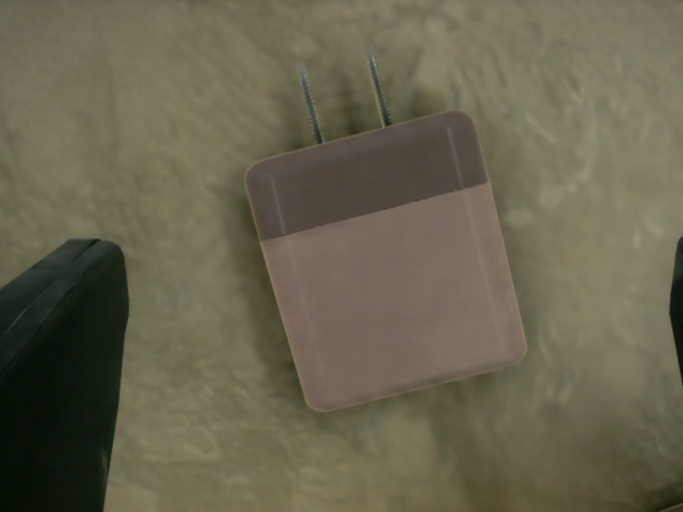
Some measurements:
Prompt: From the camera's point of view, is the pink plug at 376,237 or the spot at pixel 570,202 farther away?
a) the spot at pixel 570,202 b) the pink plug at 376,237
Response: a

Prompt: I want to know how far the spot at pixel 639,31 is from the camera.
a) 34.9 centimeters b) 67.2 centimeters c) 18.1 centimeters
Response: c

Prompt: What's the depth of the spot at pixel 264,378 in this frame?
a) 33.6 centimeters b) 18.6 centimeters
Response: b

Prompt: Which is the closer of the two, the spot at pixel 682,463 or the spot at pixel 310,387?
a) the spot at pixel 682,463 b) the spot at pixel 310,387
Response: b

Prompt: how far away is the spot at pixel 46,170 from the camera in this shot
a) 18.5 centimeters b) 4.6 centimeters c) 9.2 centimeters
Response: a

